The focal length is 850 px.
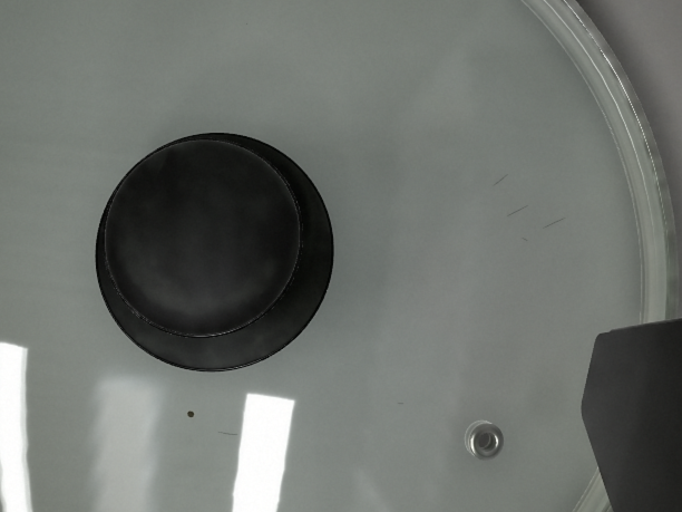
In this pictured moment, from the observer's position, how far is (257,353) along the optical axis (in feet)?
0.68

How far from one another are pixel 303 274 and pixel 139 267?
0.04 meters

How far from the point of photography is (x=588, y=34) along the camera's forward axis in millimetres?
241

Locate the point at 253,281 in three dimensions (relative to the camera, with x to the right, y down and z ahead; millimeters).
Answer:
(-19, 6, 187)

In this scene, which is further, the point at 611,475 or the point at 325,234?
the point at 325,234

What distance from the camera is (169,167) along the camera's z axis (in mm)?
191

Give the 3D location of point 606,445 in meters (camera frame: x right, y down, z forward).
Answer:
(0.027, 0.019, 0.088)

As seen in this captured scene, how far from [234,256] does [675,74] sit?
5.91 inches

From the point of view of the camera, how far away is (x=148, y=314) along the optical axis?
7.44 inches

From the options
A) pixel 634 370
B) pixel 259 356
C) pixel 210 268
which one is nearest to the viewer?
pixel 634 370

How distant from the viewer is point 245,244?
7.36 inches

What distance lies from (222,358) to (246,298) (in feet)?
0.09

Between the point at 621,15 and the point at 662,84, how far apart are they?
0.080 ft

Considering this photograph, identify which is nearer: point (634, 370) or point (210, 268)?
point (634, 370)

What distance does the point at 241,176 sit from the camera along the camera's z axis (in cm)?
19.0

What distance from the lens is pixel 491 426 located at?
214 mm

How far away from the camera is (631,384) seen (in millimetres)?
80

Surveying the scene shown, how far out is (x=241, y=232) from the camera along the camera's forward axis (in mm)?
187

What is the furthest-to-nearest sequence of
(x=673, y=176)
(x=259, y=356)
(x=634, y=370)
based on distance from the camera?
(x=673, y=176)
(x=259, y=356)
(x=634, y=370)

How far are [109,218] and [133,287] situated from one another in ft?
0.06

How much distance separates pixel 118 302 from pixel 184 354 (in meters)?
0.02

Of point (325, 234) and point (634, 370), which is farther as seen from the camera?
point (325, 234)

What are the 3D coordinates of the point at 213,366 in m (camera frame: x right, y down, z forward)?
(-0.031, 0.027, 0.207)
